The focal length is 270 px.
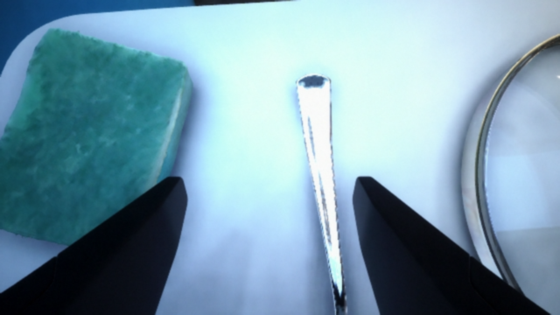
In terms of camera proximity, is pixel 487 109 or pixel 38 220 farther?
pixel 487 109

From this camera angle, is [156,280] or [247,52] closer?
[156,280]

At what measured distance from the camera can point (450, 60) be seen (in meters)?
0.140

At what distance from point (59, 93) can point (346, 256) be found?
0.137 metres

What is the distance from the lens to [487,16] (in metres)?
0.145

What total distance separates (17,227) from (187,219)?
0.193 ft

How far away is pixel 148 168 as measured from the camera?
0.353 ft

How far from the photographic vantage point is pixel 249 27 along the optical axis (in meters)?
0.137

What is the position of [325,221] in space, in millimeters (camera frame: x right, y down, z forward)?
(20, 28, 118)

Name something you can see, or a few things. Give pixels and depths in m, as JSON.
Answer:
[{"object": "silver spoon", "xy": [317, 147], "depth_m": 0.128}]

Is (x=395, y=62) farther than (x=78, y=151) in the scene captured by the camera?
Yes

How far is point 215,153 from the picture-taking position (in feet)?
0.416

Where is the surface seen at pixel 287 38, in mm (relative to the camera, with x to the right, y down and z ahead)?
(4, -59, 137)

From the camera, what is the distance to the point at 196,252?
0.120m

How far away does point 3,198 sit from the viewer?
0.101 metres

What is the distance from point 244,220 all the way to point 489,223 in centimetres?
10.4

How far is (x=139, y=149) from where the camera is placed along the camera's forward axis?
107 mm

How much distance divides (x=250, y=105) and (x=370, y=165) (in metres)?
0.064
